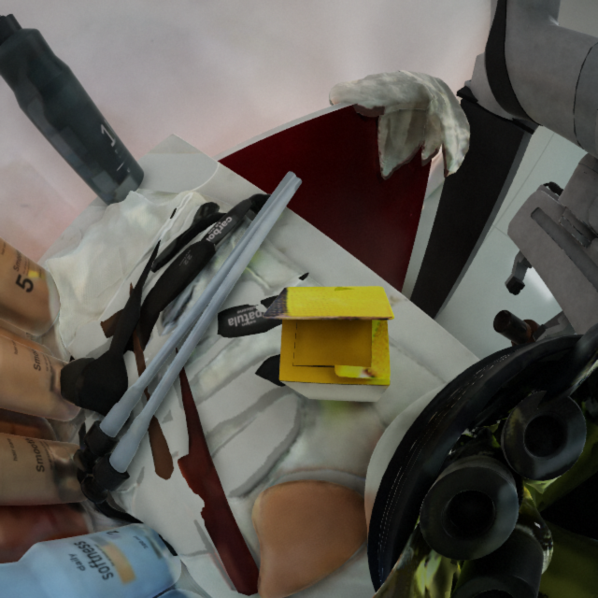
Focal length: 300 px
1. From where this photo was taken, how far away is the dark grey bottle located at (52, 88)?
About 17.0 cm.
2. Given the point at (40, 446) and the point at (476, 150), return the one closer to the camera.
The point at (40, 446).
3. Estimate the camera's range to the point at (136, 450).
About 17.9 cm.
